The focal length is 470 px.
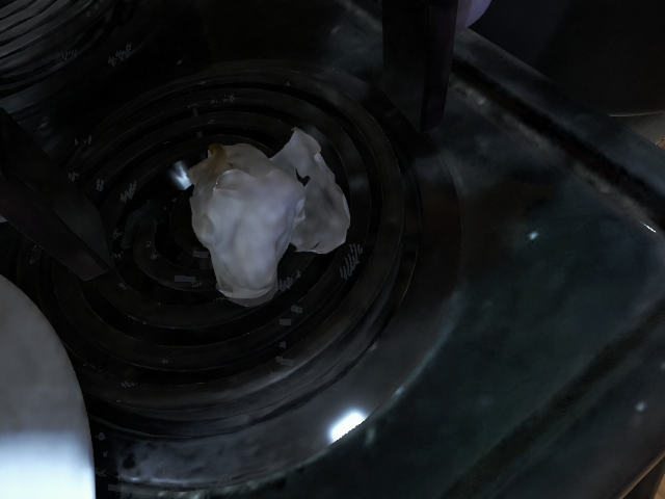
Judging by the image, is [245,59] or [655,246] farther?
[245,59]

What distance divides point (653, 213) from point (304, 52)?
0.165m

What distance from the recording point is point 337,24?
0.238m

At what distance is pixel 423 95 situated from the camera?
0.113m

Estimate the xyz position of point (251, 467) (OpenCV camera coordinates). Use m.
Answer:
(-0.024, 0.064, 0.138)

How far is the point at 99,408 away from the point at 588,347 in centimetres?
15.9

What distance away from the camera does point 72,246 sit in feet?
0.339

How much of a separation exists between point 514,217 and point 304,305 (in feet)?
0.275

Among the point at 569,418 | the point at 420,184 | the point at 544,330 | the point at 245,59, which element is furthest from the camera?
the point at 245,59

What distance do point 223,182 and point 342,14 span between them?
0.158 meters

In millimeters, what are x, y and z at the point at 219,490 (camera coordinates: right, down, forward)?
(-33, 71, 138)

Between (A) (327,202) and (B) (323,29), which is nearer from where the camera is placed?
(A) (327,202)

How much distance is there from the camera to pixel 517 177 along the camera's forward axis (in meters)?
0.180

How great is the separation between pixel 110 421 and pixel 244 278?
0.232 ft

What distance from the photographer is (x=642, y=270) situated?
0.156 metres

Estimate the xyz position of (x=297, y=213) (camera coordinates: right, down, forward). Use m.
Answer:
(-0.011, -0.011, 0.146)

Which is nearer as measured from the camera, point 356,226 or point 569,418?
point 569,418

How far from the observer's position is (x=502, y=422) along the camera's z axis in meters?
0.138

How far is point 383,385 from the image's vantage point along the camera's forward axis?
5.72 inches

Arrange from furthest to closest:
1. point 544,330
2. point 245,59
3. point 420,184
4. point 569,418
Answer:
point 245,59, point 420,184, point 544,330, point 569,418

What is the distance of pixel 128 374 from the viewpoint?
0.176 metres

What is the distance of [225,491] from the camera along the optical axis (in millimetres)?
137

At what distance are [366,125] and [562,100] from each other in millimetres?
78
